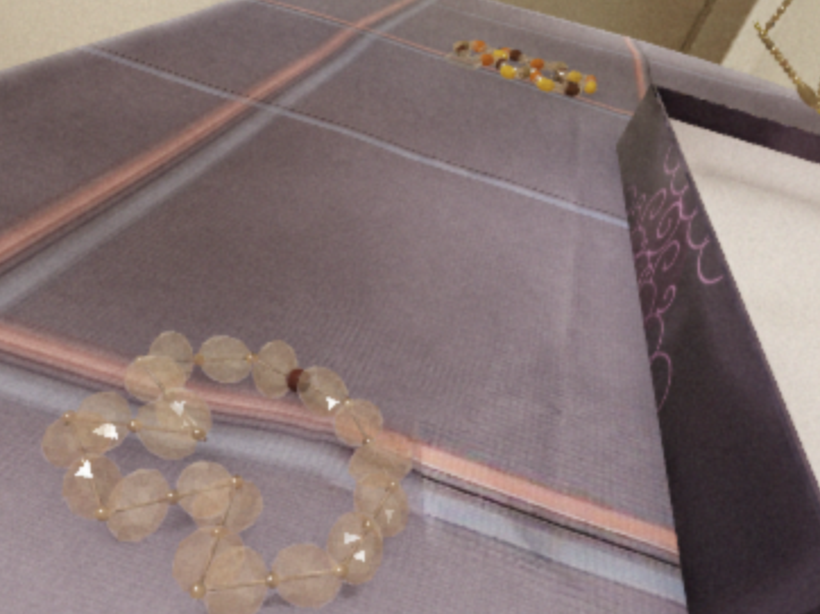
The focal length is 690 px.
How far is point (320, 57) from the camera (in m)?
0.356
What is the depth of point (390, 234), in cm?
21.6
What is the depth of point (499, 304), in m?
0.197
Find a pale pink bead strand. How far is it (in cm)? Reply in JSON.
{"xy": [379, 479], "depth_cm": 11.8}
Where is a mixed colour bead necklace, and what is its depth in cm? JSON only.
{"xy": [492, 57], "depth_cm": 41.6}
